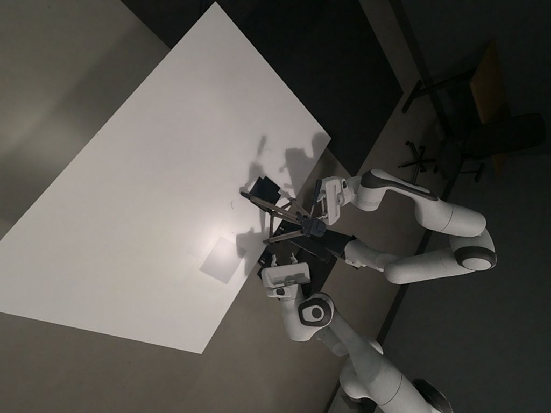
In camera coordinates, the tripod seen at (308,225) has a depth of 22.0 inches.
The distance from the camera to the point at (351,130) is 84.1 inches.
Measured in 3D, the distance from the tripod seen at (308,225) to the point at (258,44) is 69.0 inches.
Behind the point at (176,157), at a greater camera distance, sits the point at (258,44), by 32.6 inches.
From the lens, the point at (163,245) is about 28.7 inches away.
